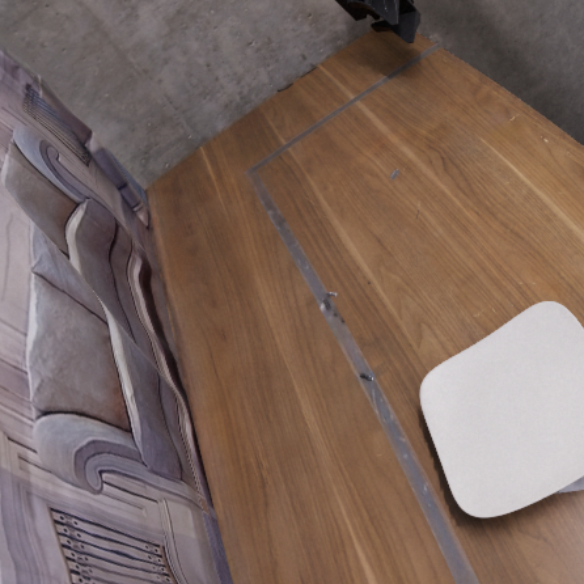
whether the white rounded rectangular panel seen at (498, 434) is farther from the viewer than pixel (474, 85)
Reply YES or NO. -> NO
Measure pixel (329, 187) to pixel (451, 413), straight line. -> roughly 0.523 m
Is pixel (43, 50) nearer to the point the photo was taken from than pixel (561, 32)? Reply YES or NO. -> YES
